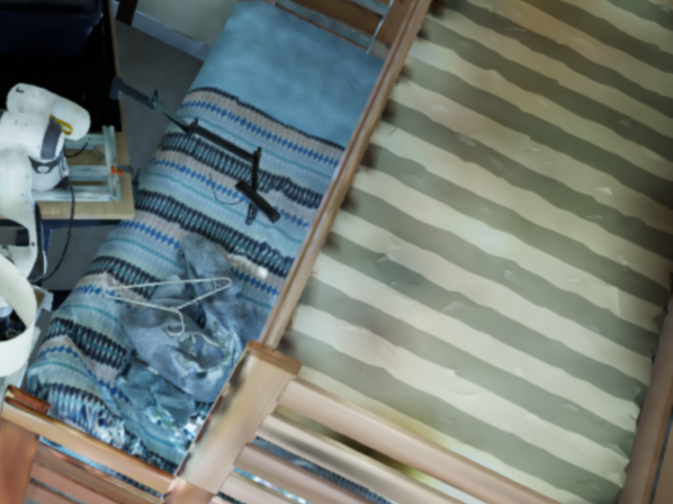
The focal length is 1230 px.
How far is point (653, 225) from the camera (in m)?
3.470
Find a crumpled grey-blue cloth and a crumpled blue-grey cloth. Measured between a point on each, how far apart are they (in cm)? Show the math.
Crumpled grey-blue cloth: at (209, 350), depth ≈ 391.5 cm
Crumpled blue-grey cloth: at (133, 374), depth ≈ 385.0 cm
Gap across the image ≈ 24.9 cm
Depth gap = 391.5 − 385.0 = 6.5 cm
Straight-line distance = √(gap across the image² + depth gap²) = √(24.9² + 6.5²) = 25.7 cm
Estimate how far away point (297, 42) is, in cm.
466.4
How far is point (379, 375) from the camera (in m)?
3.053
